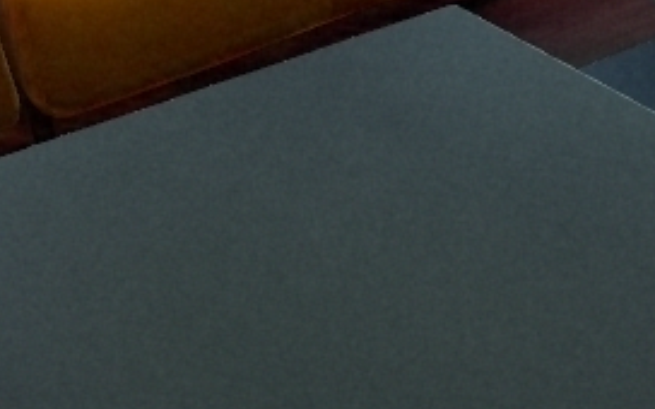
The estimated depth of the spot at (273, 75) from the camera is 60 cm.
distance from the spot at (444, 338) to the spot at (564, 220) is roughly 7 cm
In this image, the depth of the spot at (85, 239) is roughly 50 cm.
